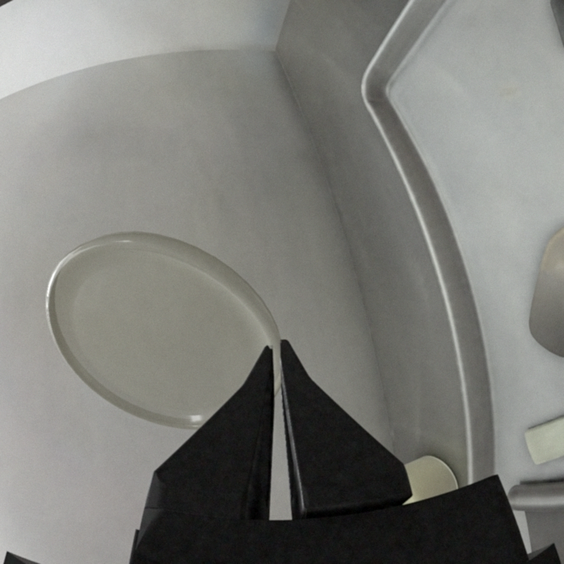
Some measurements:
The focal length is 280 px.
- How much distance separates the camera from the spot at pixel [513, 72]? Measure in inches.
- Its depth is about 4.4in.
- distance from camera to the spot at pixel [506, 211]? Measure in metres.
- Around 0.160m.
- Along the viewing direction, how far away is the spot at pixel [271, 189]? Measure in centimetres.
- I'd say 42.9cm.
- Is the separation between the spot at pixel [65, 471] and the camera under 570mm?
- yes
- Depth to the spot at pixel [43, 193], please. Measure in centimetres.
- It's about 33.2cm away.
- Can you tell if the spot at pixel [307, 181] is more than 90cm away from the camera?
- no
